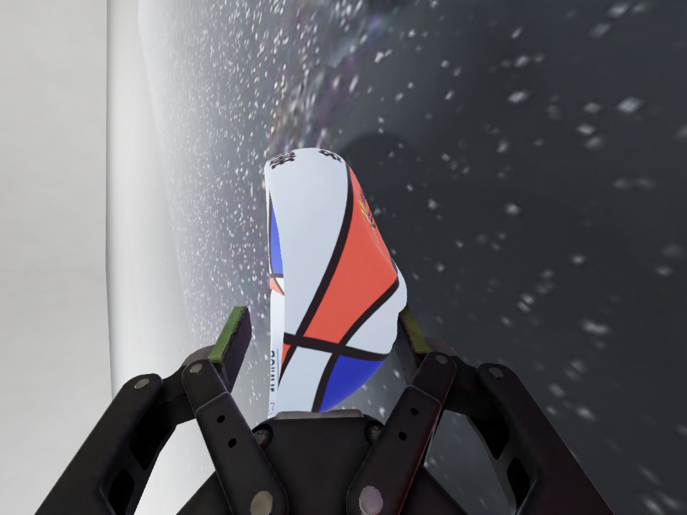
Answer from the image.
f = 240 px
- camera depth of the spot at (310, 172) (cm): 10.8
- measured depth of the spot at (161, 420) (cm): 9.1
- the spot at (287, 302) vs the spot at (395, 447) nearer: spot at (395, 447)
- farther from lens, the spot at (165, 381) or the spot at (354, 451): spot at (165, 381)
